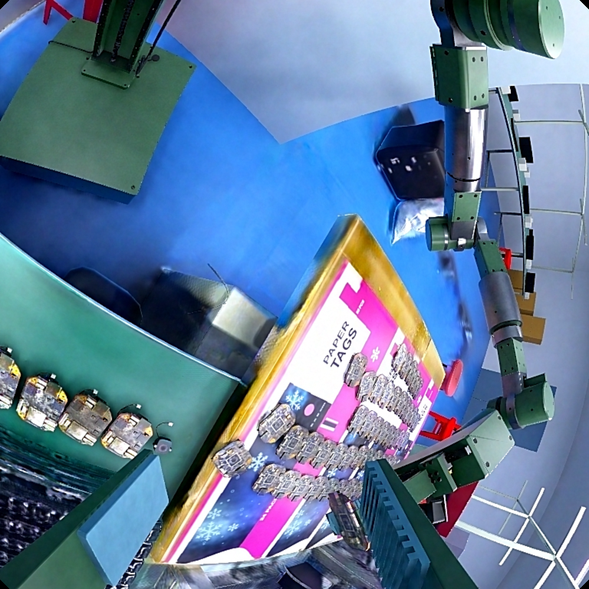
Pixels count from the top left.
Need depth of point (314, 573) from the camera. Report lengths in millimetres. Tell me briefly. Answer: The depth is 460 millimeters.
Taking 700 millimeters as the threshold, is point (223, 404) beyond it from the camera? (yes/no) Answer: no
Which is further into the scene, point (346, 93) or point (386, 274)? Tell me briefly. Answer: Looks like point (346, 93).
